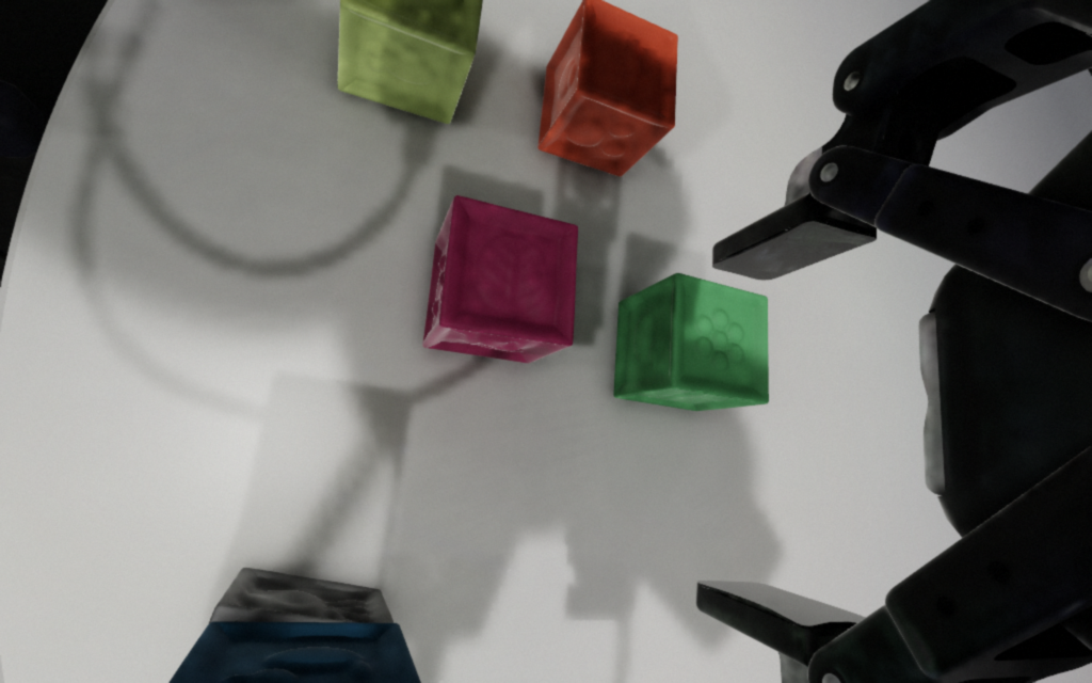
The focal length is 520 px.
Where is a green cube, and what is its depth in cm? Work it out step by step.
Position in the image: (701, 369)
Endpoints: (616, 338), (767, 346)
Size in the image = sqrt((767 - 616)^2 + (346 - 338)^2) = 151 px
Real size ≈ 7.4 cm
Depth = focal length * real size / size in the image = 520 * 7.4 / 151 = 25.5 cm
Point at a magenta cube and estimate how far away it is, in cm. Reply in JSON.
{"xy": [483, 276], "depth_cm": 20.6}
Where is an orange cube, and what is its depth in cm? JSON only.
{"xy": [608, 70], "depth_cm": 24.8}
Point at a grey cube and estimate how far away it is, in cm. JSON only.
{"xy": [283, 596], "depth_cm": 17.8}
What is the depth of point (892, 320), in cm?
37.4
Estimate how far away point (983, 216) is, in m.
0.078
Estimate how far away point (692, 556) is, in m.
0.277
